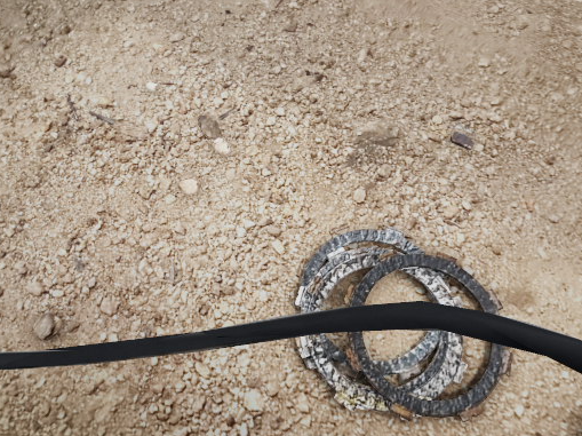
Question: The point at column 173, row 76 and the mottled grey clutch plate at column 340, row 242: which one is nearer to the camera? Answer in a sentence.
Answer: The mottled grey clutch plate at column 340, row 242 is the nearer one.

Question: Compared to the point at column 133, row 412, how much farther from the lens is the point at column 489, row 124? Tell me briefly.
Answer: 8.6 centimeters behind.

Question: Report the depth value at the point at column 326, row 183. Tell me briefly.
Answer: Looks like 38.2 centimeters.

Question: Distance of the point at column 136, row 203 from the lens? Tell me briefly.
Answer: Maybe 37.6 centimeters.

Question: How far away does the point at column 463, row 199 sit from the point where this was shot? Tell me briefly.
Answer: 36.1 centimeters or so.

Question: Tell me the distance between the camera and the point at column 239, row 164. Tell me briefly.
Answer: About 39.6 centimeters.

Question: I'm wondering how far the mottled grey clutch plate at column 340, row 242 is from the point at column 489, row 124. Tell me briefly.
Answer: Estimated: 18.4 centimeters.

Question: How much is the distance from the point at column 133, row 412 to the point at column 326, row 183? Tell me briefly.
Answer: approx 23.8 centimeters

